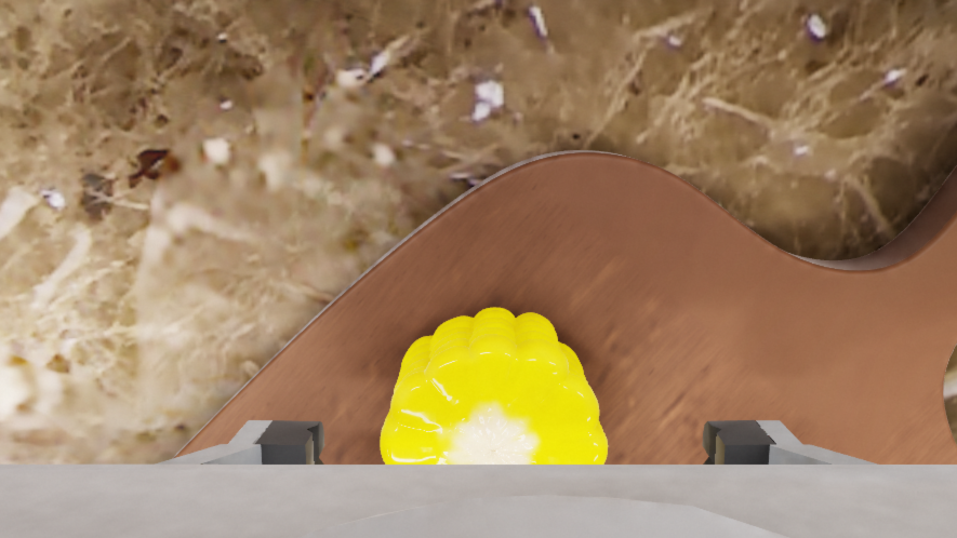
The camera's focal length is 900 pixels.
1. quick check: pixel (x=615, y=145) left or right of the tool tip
right
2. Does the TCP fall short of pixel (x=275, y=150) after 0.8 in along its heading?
yes
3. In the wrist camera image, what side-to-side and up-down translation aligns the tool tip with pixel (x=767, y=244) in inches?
right: 2.3 / up: 1.6
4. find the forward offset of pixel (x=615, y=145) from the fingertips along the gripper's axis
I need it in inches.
1.8
